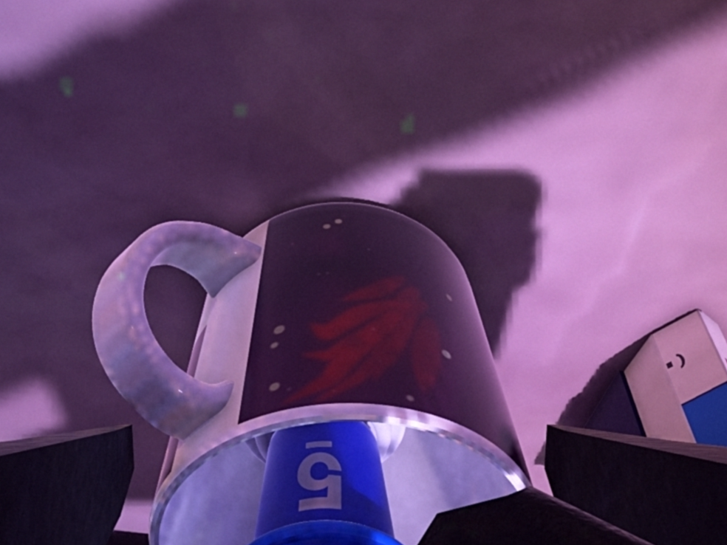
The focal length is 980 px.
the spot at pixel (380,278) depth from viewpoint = 21.0 centimeters
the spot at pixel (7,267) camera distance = 24.8 centimeters
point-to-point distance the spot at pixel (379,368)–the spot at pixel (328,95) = 6.9 centimeters
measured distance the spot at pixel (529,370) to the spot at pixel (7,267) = 14.3 centimeters
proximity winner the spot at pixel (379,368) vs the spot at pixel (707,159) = The spot at pixel (379,368)
